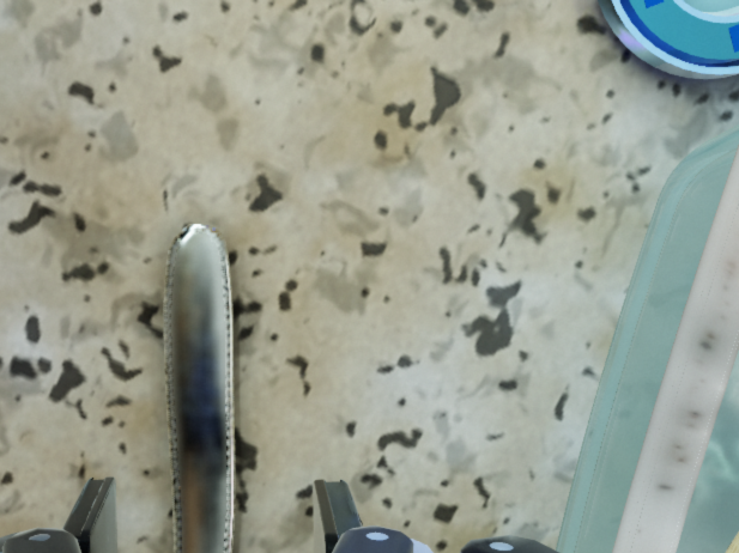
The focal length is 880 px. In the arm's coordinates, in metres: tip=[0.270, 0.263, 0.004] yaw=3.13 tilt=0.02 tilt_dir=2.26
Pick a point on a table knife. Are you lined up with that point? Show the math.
Table knife: at (205, 420)
Spot straight below the gripper: (220, 493)
Error right in the image ≈ -0.003 m
Error up in the image ≈ 0.018 m
Image right, in the arm's axes = (cos(yaw), sin(yaw)) = (cos(3.13), sin(3.13)) = (-1.000, 0.012)
Image up, in the arm's axes = (-sin(yaw), cos(yaw)) = (-0.012, -1.000)
Move = error right * image right + error up * image up = -0.003 * (-1.000, 0.012) + 0.018 * (-0.012, -1.000) = (0.003, -0.018) m
Goal = tip + move = (0.270, 0.263) + (0.003, -0.018) = (0.273, 0.245) m
Length of the move = sqrt(0.003^2 + (-0.018)^2) = 0.018 m
Lined up (within 0.02 m)? 0.018 < 0.02, so yes
